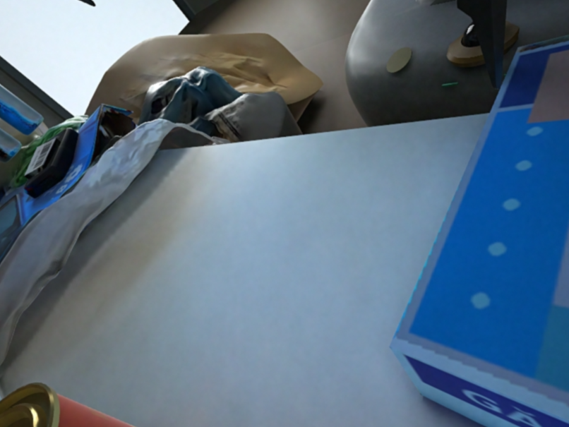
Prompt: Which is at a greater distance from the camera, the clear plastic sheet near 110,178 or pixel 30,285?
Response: The clear plastic sheet near 110,178

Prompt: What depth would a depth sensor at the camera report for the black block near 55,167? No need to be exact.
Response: Approximately 41 cm

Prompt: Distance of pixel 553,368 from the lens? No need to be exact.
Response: Approximately 8 cm

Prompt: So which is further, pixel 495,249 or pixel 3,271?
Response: Pixel 3,271

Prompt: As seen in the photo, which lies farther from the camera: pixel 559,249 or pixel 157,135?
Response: Pixel 157,135

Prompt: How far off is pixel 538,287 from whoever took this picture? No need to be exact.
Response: Approximately 9 cm

